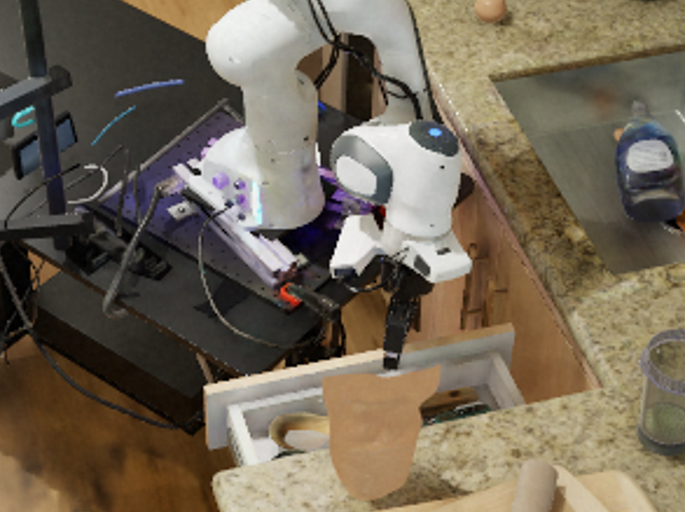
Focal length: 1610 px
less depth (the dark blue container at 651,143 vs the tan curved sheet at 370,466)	tan curved sheet
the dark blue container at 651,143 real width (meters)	0.11
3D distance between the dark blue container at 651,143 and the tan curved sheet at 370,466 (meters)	1.00
